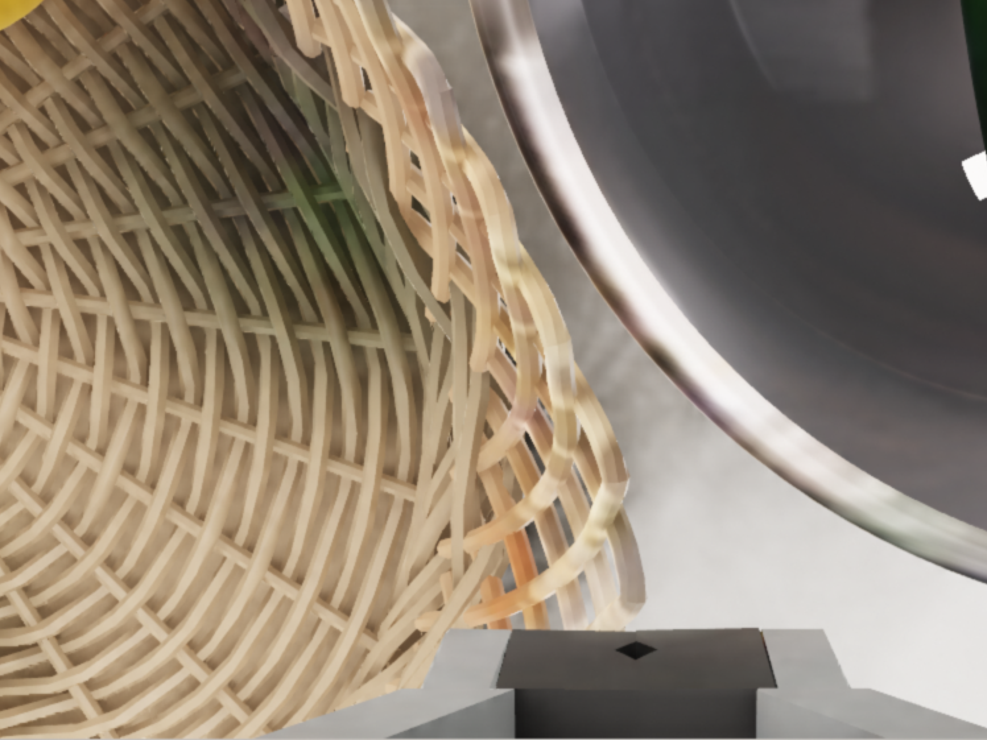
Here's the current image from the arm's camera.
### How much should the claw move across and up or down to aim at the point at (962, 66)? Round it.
5 cm right; 6 cm up

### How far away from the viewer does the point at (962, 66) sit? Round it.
approx. 23 cm

